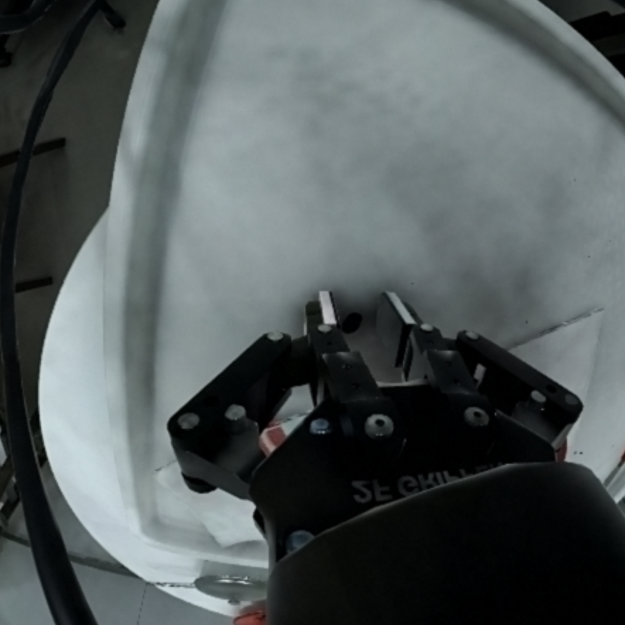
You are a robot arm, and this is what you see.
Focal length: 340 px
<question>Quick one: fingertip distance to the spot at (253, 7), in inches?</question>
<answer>6.3 inches from the fingertips.</answer>
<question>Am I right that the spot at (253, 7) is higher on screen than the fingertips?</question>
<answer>Yes.</answer>
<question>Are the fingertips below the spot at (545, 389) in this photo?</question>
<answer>No.</answer>
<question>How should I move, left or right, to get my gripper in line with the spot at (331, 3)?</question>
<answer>Left, that's it.</answer>
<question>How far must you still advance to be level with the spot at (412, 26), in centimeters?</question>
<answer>I'd say 0.6 centimeters.</answer>
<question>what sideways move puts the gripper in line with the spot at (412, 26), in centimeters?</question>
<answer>Should be 2.5 centimeters right.</answer>
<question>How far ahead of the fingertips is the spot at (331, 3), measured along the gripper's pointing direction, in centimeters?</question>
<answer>That'd be 0.6 centimeters.</answer>
